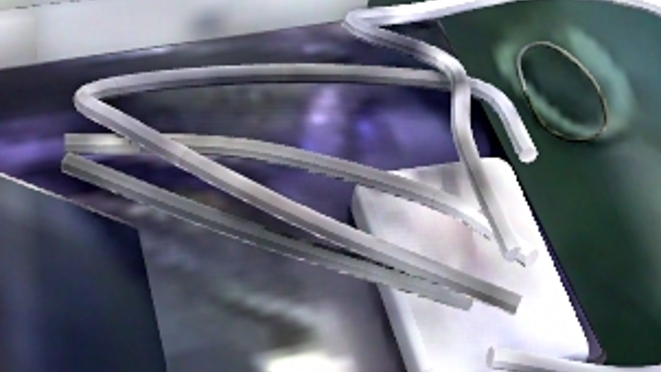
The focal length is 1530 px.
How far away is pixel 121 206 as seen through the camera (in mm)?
353

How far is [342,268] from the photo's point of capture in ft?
1.06

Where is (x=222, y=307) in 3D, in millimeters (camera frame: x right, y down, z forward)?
(-24, 27, 340)

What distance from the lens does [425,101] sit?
0.39m

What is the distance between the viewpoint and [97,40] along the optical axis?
17.21 inches

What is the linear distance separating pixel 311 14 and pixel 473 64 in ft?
0.23

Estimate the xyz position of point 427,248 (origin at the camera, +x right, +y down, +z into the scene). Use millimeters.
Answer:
(22, 14, 344)

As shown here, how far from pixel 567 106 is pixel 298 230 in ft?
0.54

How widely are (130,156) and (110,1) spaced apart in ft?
0.26

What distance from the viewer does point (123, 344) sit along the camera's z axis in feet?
1.06

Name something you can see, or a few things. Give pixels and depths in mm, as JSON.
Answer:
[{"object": "cable", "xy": [349, 259], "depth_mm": 324}]

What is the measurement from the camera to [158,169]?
14.24 inches

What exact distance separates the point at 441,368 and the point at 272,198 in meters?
0.05

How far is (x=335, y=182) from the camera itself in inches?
14.43

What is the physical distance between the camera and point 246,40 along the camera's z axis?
0.39 metres
